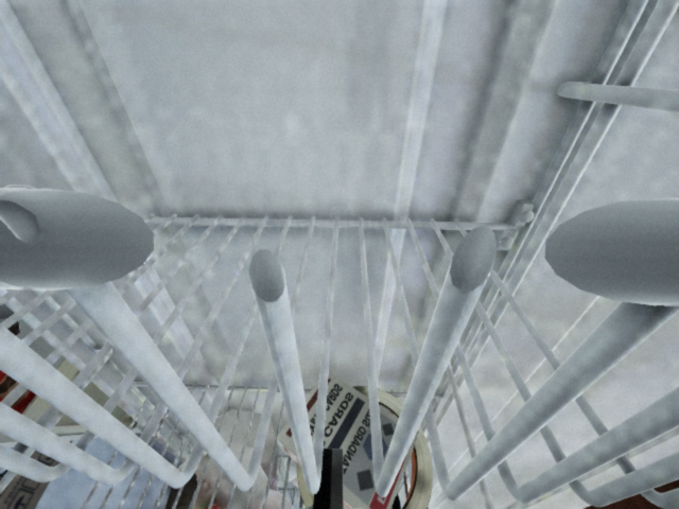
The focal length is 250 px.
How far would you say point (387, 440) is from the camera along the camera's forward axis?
0.186 meters

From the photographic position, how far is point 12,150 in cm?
12.7

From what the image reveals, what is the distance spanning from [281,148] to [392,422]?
206 mm

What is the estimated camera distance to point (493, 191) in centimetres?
13.2

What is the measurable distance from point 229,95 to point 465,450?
1.541 ft

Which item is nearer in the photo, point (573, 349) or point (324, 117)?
point (324, 117)

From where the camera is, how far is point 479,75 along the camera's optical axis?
0.111 m

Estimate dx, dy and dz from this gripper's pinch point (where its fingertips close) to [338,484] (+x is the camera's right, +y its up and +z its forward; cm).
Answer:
(0.4, 1.1, -2.0)

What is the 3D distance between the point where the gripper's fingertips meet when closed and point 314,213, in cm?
12.8

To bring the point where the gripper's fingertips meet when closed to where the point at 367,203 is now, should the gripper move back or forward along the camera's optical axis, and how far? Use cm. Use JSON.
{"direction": "forward", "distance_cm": 2.1}

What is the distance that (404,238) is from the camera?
6.34 inches

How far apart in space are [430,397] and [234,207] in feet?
0.478

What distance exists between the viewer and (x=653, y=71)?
101 mm

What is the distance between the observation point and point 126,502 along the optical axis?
100.3cm

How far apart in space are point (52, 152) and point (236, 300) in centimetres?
12.6

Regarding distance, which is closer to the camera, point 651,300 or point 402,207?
point 651,300

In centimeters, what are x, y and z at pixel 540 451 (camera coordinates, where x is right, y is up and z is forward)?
(27.9, -27.3, 35.3)

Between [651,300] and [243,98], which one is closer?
[651,300]

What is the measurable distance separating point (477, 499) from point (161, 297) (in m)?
0.714

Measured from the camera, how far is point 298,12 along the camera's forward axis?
3.81 inches

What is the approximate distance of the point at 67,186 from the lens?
0.138 meters

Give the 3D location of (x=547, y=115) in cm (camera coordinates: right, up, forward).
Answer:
(9.1, 6.1, 11.1)

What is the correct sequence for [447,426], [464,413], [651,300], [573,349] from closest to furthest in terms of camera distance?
[651,300] < [464,413] < [573,349] < [447,426]

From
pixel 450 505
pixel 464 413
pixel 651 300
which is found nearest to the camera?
pixel 651 300

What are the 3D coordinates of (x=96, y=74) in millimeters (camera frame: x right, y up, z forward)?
(-110, 81, 115)

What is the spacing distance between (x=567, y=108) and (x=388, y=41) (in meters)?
0.082

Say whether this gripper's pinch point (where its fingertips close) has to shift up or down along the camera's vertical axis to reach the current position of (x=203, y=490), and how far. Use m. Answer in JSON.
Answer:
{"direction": "down", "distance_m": 0.137}
